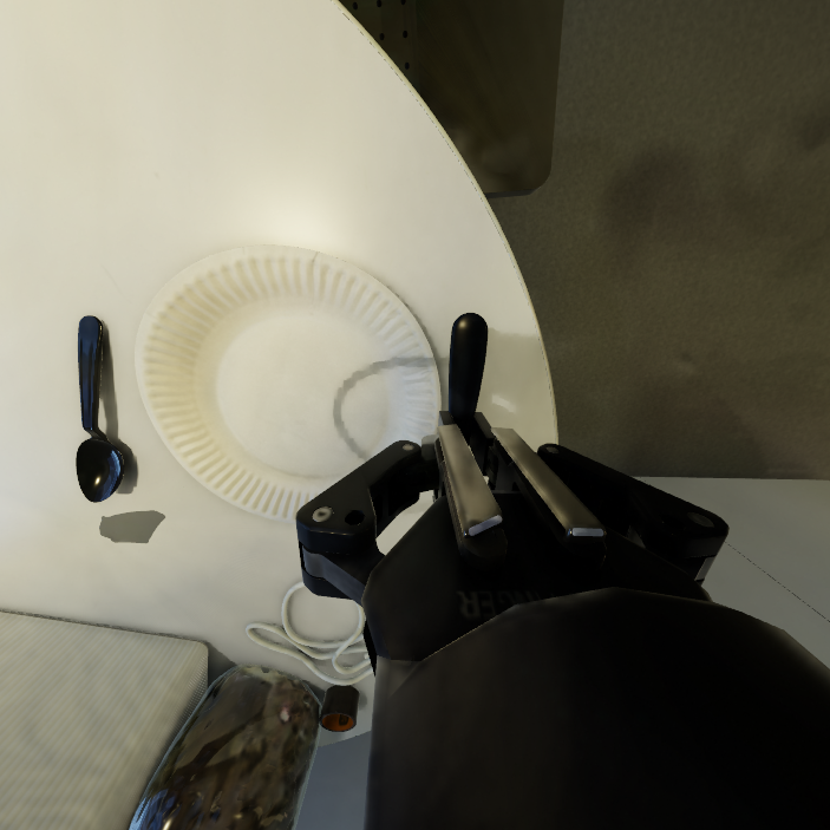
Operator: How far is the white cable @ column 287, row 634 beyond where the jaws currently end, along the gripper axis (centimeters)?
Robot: About 5.4cm
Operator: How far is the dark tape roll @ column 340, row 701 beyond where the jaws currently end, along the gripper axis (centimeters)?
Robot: About 4.1cm
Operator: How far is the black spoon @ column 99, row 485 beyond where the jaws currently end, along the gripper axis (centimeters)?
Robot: About 4.9cm
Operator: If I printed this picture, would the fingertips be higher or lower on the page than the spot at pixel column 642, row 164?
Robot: Lower
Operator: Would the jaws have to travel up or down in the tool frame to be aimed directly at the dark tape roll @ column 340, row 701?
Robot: Down
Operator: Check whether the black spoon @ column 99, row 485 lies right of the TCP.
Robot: No
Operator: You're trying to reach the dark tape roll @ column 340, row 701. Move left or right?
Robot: Left
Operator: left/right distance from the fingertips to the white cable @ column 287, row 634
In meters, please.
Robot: Left 0.174m
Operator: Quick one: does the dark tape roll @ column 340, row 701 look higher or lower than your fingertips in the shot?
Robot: Lower
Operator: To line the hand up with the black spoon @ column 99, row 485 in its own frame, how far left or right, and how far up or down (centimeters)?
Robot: Left 30.3cm, down 7.8cm
